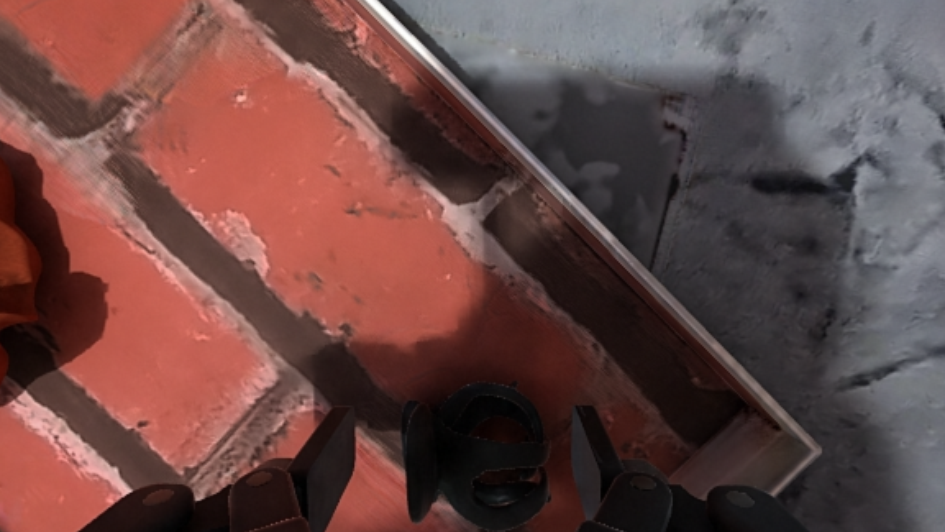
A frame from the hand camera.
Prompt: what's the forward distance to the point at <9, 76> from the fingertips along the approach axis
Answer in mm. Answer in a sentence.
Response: Counting only the direction the gripper points, the point at <9, 76> is ahead of the jaw tips by 19 mm.

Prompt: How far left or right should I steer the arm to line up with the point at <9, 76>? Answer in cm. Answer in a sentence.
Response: The side offset from the fingertips to the point at <9, 76> works out to 16.1 cm to the left.

